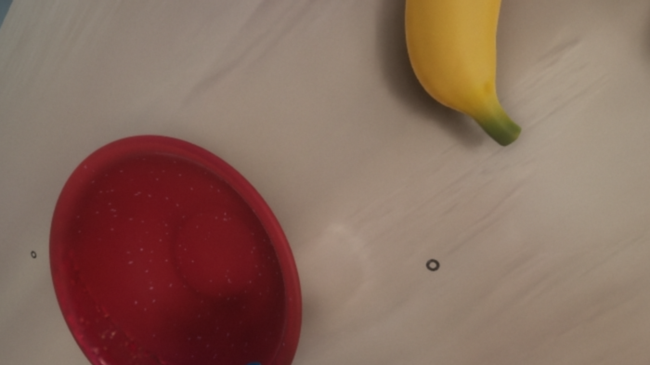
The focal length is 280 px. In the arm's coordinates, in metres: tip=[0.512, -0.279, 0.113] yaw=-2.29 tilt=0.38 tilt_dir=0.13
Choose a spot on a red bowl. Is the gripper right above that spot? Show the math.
Red bowl: pixel (203, 287)
Going straight down, the gripper lands at: (332, 281)
Error right in the picture ≈ -0.096 m
Error up in the picture ≈ -0.016 m
Picture right, in the arm's axes = (cos(yaw), sin(yaw)) = (cos(-2.29), sin(-2.29)) = (-0.659, -0.752)
Picture up, in the arm's axes = (-sin(yaw), cos(yaw)) = (0.752, -0.659)
Move = error right × picture right + error up × picture up = -0.096 × (-0.659, -0.752) + (-0.016) × (0.752, -0.659) = (0.051, 0.083) m
Goal = tip + move = (0.512, -0.279) + (0.051, 0.083) = (0.563, -0.196) m
Distance to move = √(0.051² + 0.083²) = 0.097 m
Lined up (within 0.02 m)? 0.097 ≥ 0.02, so no
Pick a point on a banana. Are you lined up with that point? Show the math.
Banana: pixel (466, 39)
Going straight down, the gripper lands at: (332, 281)
Error right in the picture ≈ 0.058 m
Error up in the picture ≈ 0.127 m
Picture right, in the arm's axes = (cos(yaw), sin(yaw)) = (cos(-2.29), sin(-2.29)) = (-0.659, -0.752)
Picture up, in the arm's axes = (-sin(yaw), cos(yaw)) = (0.752, -0.659)
Move = error right × picture right + error up × picture up = 0.058 × (-0.659, -0.752) + 0.127 × (0.752, -0.659) = (0.057, -0.127) m
Goal = tip + move = (0.512, -0.279) + (0.057, -0.127) = (0.569, -0.406) m
Distance to move = √(0.057² + (-0.127)²) = 0.139 m
Lined up (within 0.02 m)? 0.139 ≥ 0.02, so no
